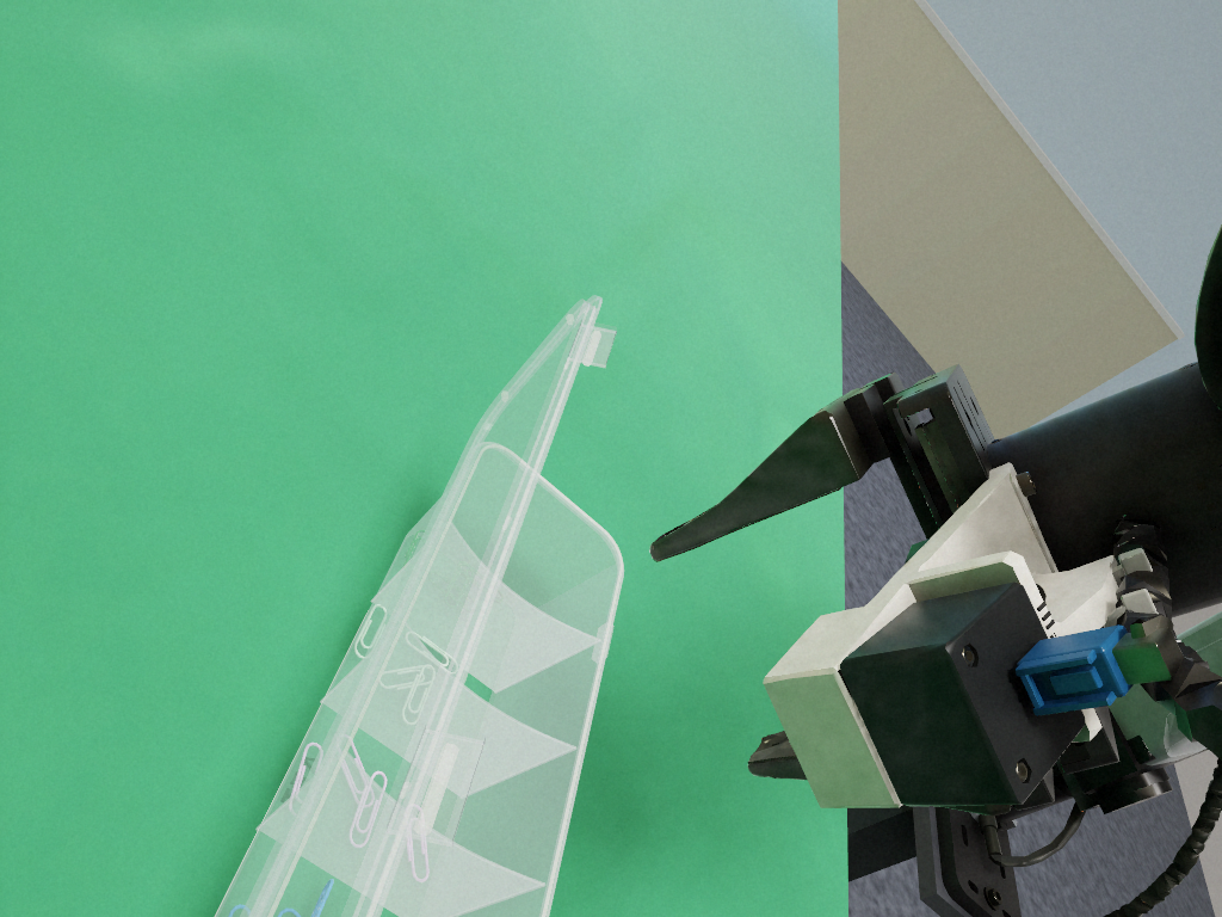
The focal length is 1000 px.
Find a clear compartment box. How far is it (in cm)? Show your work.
Position in the image: (500, 658)
Endpoints: (378, 591), (596, 701)
Apparent size = √((596 - 378)² + (701 - 591)²) = 244 px
Actual size ≈ 9.8 cm
Depth = focal length × actual size / apparent size = 1000 × 9.8 / 244 = 40.2 cm
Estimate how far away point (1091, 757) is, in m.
0.238
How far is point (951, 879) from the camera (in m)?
0.601
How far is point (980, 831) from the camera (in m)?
0.651
